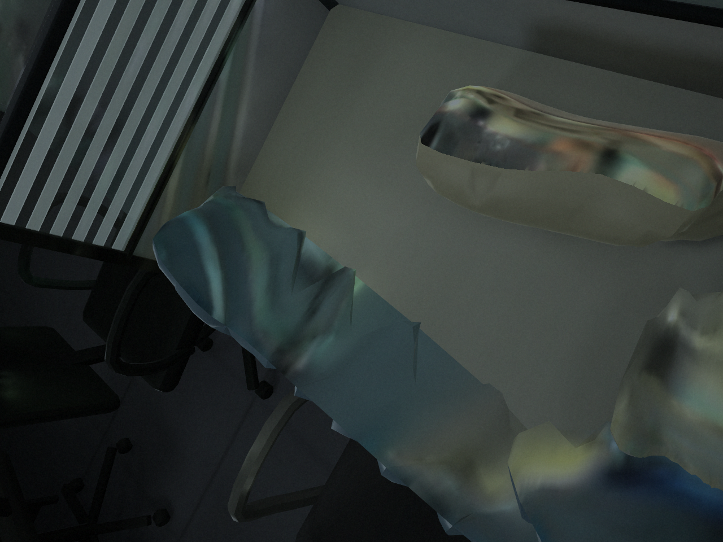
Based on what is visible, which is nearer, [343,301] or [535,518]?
[535,518]

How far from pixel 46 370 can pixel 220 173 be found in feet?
2.570

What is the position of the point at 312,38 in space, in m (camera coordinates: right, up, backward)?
(-0.080, 0.377, -0.858)

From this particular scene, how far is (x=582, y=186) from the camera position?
457 mm

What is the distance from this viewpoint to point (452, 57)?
0.712 meters

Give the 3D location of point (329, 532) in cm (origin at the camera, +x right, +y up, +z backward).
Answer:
(-5.9, -48.3, -98.1)

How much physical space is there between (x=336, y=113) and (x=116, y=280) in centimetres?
98.9

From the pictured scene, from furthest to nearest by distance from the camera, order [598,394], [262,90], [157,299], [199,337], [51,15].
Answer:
[199,337] > [157,299] > [262,90] > [51,15] > [598,394]

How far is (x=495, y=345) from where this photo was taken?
0.608m

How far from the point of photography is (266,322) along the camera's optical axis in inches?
29.83

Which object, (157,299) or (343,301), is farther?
(157,299)

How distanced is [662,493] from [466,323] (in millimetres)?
261

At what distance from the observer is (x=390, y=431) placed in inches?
23.90

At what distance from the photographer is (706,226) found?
0.481m

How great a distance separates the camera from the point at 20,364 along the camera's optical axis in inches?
49.47

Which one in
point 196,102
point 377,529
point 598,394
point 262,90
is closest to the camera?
point 598,394

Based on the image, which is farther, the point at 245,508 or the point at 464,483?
the point at 245,508

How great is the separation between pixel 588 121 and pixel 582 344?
0.742 feet

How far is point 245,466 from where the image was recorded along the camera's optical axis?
2.799 feet

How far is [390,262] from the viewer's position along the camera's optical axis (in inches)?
27.76

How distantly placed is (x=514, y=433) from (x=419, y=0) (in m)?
0.538

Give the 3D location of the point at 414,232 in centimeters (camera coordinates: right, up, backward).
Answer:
(6.9, 5.0, -69.4)

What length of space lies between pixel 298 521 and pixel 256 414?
0.359 m
